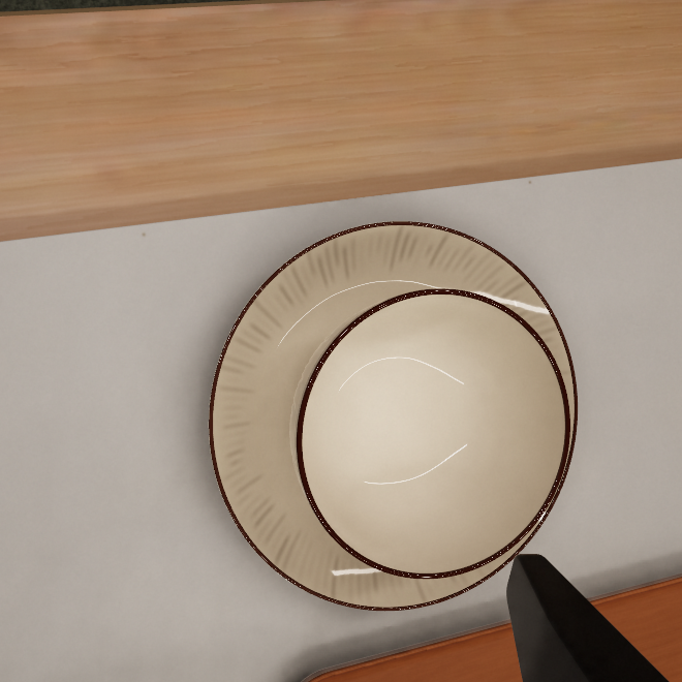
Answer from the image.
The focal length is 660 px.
> The white bowl near 380,467 closer than 420 mm to the lens?
Yes
> The surface at 305,257 closer than 400 mm to the lens?
Yes
> The surface at 299,607 closer than 200 mm to the lens?
No
